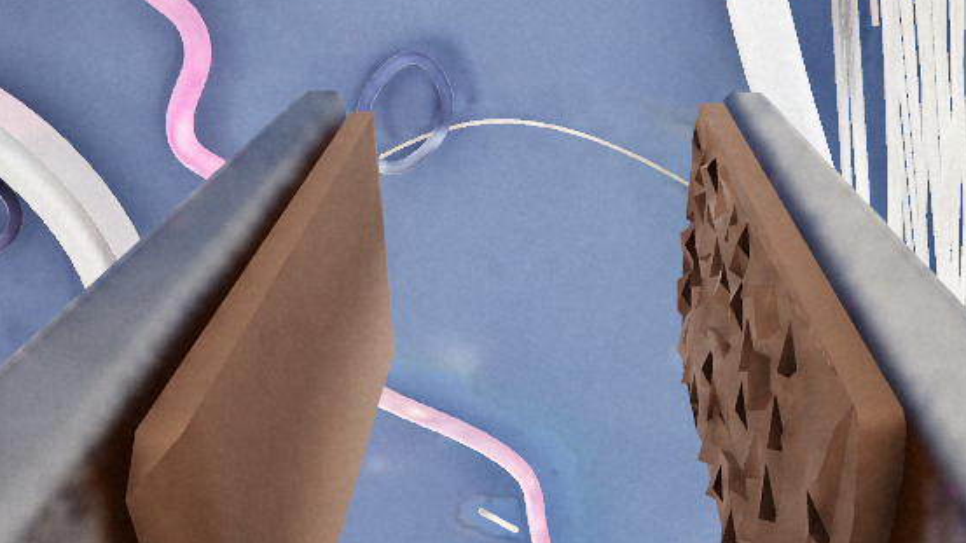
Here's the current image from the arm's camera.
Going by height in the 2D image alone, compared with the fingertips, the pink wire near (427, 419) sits lower.
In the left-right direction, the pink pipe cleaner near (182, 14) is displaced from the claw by 6 cm left.
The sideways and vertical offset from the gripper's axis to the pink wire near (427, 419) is 2 cm left and 7 cm down.
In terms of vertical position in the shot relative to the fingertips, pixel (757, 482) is further down.
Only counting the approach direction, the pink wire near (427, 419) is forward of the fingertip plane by 7 cm.
